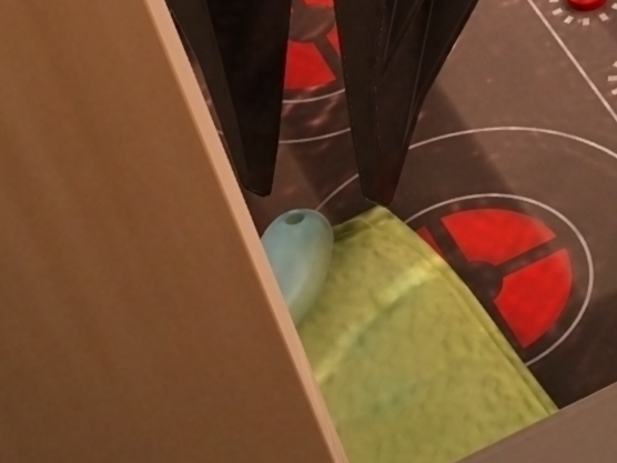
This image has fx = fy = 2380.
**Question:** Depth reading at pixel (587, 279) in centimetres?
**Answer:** about 60.0 cm

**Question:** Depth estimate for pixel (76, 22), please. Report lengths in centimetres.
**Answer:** about 36.9 cm

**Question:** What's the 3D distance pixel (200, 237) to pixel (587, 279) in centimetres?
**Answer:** about 21.0 cm

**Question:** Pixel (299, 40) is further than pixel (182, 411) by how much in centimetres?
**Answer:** about 23.9 cm

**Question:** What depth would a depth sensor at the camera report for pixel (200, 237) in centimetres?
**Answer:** about 41.0 cm

